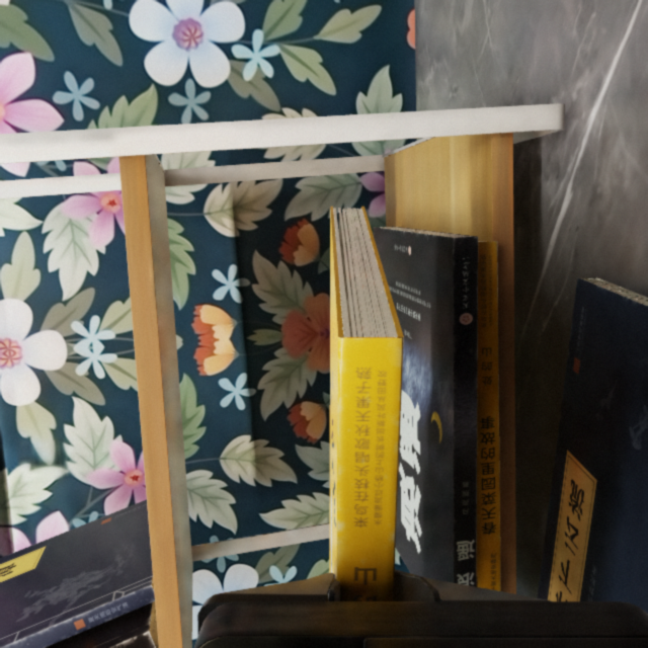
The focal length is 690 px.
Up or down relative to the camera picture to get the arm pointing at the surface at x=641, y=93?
In the picture, up.
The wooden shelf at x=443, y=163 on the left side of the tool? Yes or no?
no
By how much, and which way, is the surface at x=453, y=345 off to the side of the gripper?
Something like 2.0 in right.
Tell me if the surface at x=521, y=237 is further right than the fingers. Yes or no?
yes
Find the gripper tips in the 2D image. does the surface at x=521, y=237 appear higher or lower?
The surface at x=521, y=237 is higher in the 2D image.
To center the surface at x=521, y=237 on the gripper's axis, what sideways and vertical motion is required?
The in-plane displacement from the gripper axis to the surface at x=521, y=237 amounts to 4.0 in right and 4.2 in up.
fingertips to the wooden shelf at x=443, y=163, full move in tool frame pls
Move 2.3 in right, 5.9 in up and 8.8 in forward.
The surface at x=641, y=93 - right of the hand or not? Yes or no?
yes
